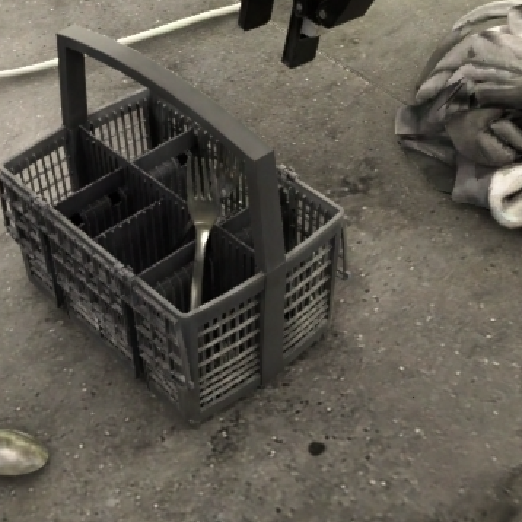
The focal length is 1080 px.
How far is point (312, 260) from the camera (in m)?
0.743
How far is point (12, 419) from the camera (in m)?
0.773
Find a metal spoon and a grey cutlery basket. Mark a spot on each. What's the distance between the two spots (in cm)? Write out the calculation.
Metal spoon: at (2, 446), depth ≈ 73.1 cm
Grey cutlery basket: at (92, 273), depth ≈ 74.6 cm
Offset in the image plane ≈ 13.2 cm
Depth offset = 74.6 - 73.1 = 1.5 cm
Total distance = √(offset in the image plane² + depth offset²) = √(13.2² + 1.5²) = 13.3 cm
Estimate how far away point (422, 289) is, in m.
0.847
